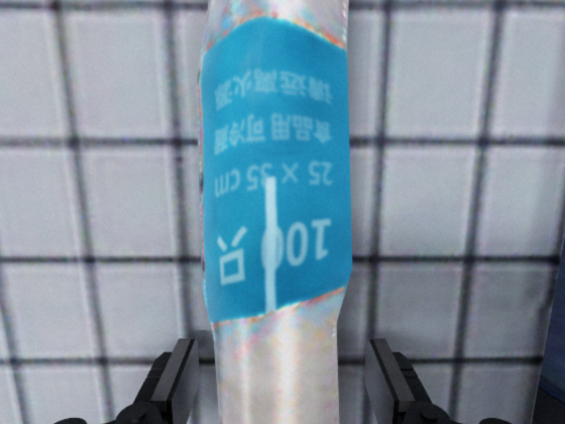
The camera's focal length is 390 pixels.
Q1. Depth of the surface at [205, 257] from the viewer? Answer in a sentence.
A1. The estimated depth of the surface at [205, 257] from the camera is 13.3 centimeters.

Q2. Determine whether the surface at [276, 56] is positioned farther from the camera than the surface at [317, 250]. (Y/N)
A2. N

Q3. Find how much deeper the surface at [178, 391] is than the surface at [229, 77] in this image. Answer in a sentence.
A3. Measured from the camera, the surface at [178, 391] sits behind the surface at [229, 77] by 2.4 centimeters.

Q4. depth of the surface at [276, 317]
Answer in a sentence.
A4. Seen from the camera, the surface at [276, 317] lies at a depth of 12.1 centimeters.

Q5. Would you say the surface at [228, 130] sits under 5 centimeters away from the camera? (Y/N)
A5. N

